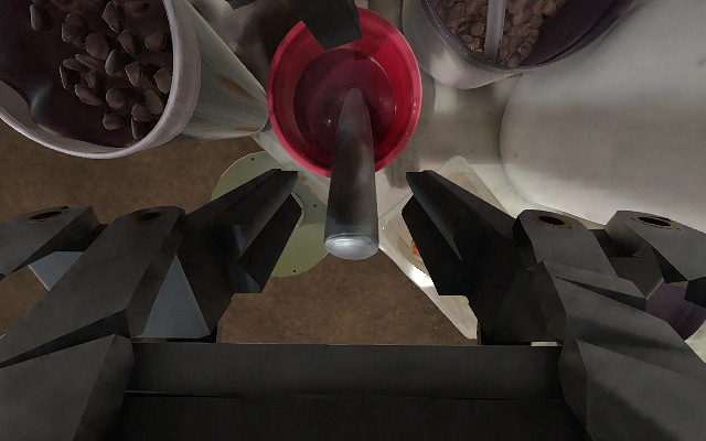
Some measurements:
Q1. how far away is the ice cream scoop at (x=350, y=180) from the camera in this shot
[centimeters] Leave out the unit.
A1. 11.9

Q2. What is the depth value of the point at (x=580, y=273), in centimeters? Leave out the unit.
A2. 2.8

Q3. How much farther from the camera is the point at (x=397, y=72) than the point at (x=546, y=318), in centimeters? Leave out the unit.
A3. 12.5

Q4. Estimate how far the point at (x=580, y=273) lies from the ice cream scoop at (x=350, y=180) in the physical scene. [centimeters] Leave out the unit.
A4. 10.0

